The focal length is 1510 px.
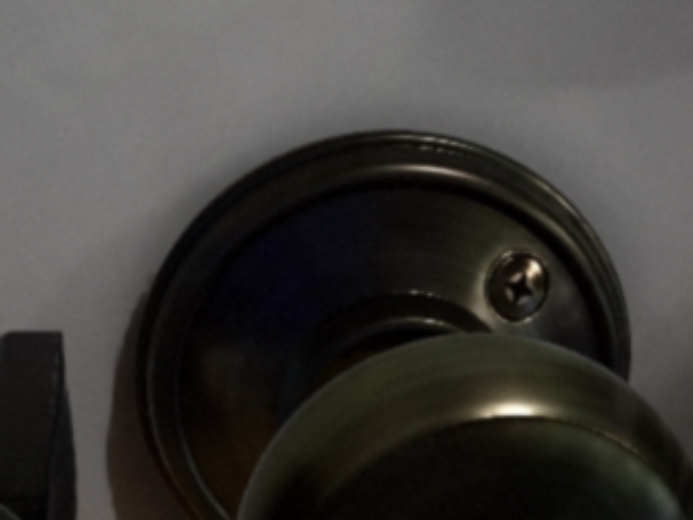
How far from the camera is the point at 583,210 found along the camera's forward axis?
21.0cm

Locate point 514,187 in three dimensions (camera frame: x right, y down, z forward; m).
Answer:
(0.021, -0.009, 0.199)

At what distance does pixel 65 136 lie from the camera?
19.5 centimetres

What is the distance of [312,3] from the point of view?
195 millimetres

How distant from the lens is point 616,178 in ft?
0.686

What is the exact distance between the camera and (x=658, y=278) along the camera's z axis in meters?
0.215

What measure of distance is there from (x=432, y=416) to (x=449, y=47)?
0.065 meters

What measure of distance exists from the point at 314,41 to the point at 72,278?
46 millimetres

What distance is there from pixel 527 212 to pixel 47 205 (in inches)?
2.47

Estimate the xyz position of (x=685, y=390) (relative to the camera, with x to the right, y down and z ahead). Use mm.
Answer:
(47, 18, 221)

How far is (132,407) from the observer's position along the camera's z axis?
210 millimetres

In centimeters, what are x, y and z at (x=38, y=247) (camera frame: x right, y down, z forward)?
(-4.1, -0.2, 20.0)

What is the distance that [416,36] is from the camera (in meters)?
0.198

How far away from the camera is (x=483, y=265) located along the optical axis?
19.8 centimetres

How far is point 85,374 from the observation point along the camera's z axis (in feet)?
0.678
